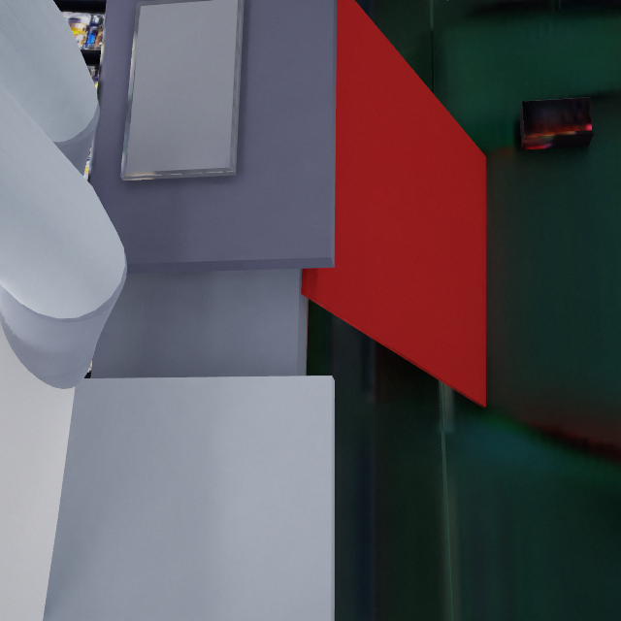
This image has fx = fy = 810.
**Quick one: depth of the grey rectangular panel seen at (179, 91)? Answer in centimeters. Tell me briefly.**
Around 69.2 cm.

**Width of the black box seen at (539, 128) please. Answer in centimeters. Tell me briefly.**
Looks like 6.8 cm.

**Give me the longest visible dimension of the black box seen at (539, 128). Answer in centimeters. Tell me briefly.**
About 9.7 cm.

**What's the distance between the grey rectangular panel seen at (179, 91) and the black box seen at (539, 128)? Answer in centimeters. Tell me briefly.**
Close to 61.0 cm.

